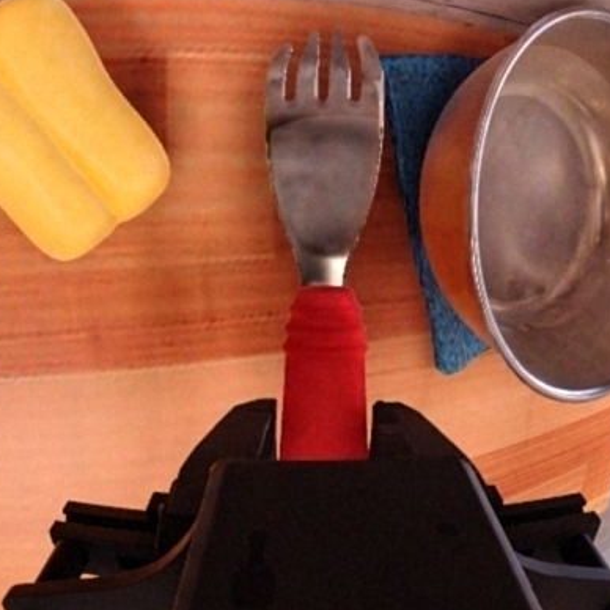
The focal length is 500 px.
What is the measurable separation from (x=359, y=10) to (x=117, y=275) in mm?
111

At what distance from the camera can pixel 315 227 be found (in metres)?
0.105

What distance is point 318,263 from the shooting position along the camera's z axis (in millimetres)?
108

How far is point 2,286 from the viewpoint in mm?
124

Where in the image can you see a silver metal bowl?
(569,233)

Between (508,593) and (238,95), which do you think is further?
(238,95)

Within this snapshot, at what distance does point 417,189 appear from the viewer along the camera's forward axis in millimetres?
152

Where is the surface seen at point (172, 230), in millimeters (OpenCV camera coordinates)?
(-38, -21, 137)

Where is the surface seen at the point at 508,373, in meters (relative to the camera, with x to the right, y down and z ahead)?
(0.083, 0.029, 0.192)

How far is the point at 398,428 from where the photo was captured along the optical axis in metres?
0.104

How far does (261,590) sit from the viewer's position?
0.033 meters

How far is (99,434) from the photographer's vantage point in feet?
0.472

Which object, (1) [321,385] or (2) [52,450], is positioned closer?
(1) [321,385]

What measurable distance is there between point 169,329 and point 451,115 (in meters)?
0.101

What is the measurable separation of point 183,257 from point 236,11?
0.074 metres

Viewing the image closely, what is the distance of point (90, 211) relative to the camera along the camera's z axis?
9.6cm

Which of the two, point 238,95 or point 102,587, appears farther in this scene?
point 238,95

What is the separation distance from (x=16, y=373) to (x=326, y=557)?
0.421 ft

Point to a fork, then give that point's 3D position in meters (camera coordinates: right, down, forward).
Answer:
(330, 153), at (0.005, -0.032, 0.101)
